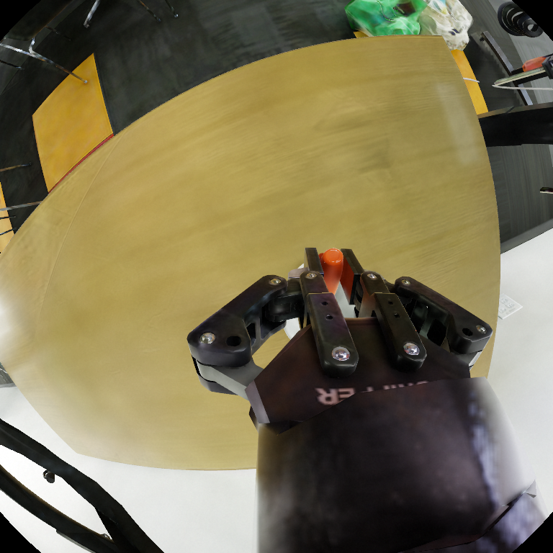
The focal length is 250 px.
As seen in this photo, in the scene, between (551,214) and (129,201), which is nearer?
(129,201)

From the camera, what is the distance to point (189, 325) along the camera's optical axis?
36.2 cm

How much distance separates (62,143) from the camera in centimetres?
90.3

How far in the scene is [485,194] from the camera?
27.1 centimetres

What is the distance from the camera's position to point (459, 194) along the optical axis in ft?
0.906

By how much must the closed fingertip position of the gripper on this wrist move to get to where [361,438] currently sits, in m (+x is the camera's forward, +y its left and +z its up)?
(-0.135, 0.020, -0.039)

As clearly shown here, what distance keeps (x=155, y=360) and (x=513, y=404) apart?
814mm

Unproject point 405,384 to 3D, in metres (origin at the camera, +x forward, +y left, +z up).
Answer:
(0.067, -0.041, -0.035)

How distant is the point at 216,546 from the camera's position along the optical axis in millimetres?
315

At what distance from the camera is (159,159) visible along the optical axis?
0.278 meters

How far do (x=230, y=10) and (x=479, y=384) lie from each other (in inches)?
56.72

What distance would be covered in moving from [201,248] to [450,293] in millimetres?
379

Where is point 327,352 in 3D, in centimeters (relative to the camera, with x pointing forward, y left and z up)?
(7.5, -1.6, -2.4)

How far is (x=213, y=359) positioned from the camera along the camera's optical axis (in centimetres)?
8.3

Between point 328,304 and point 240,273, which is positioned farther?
point 240,273

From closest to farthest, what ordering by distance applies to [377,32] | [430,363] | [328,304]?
[430,363]
[328,304]
[377,32]

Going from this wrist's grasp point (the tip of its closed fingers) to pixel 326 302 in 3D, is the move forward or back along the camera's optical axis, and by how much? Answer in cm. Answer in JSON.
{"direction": "back", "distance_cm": 7.2}

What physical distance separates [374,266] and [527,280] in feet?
3.214

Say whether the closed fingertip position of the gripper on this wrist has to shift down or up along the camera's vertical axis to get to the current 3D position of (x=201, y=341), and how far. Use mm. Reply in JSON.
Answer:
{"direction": "down", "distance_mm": 33}

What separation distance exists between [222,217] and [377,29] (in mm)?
1022

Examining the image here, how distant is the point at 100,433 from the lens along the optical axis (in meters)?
0.528

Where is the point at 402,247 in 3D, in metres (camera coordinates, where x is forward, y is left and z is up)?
(0.308, -0.170, 0.040)

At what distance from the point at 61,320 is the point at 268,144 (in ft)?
1.694

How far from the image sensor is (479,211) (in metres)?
0.282

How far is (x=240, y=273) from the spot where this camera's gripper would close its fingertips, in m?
0.179

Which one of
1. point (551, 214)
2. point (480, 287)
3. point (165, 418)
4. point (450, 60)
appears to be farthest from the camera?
point (551, 214)

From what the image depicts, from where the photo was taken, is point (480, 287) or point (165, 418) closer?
point (480, 287)
